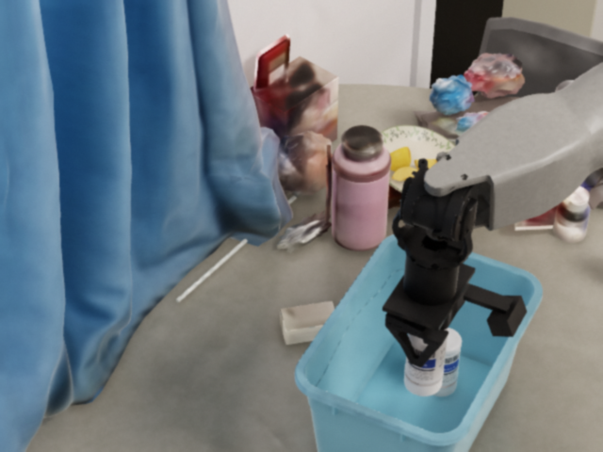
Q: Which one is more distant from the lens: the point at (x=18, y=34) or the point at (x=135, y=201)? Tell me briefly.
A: Farther: the point at (x=135, y=201)
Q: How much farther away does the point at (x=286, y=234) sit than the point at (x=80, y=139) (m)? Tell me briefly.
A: About 0.4 m further away.
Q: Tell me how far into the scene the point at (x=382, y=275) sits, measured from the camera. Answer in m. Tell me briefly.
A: Approximately 1.8 m.
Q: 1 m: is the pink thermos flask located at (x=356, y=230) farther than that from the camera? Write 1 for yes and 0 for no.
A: 1
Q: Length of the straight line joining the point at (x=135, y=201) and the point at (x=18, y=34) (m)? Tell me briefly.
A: Estimated: 0.5 m.
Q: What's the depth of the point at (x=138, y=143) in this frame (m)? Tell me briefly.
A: The depth is 1.8 m.
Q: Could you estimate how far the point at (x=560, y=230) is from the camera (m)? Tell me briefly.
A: Depth: 2.1 m.
